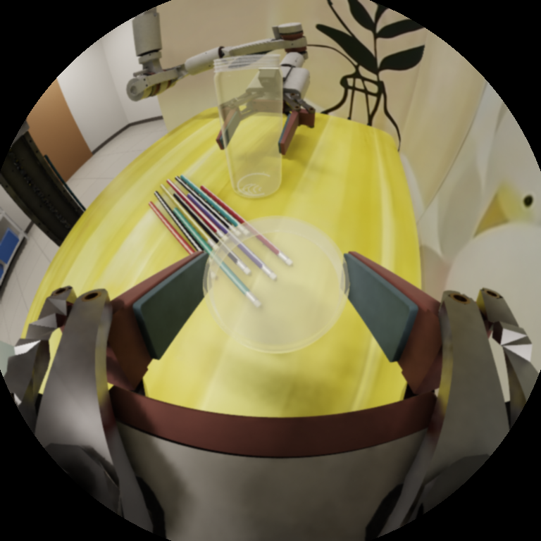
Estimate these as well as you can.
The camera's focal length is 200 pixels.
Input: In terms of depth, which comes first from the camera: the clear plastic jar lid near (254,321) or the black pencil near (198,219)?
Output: clear plastic jar lid
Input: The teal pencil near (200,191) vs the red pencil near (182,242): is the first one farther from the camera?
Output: Yes
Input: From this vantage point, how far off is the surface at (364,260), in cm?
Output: 8.0
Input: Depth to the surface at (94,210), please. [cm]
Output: 27.4
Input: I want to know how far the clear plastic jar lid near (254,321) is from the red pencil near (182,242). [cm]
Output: 17.2
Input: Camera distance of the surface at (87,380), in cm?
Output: 1.4
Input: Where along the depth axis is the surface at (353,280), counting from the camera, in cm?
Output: 8.3
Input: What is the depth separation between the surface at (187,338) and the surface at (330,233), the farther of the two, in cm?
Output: 5.4
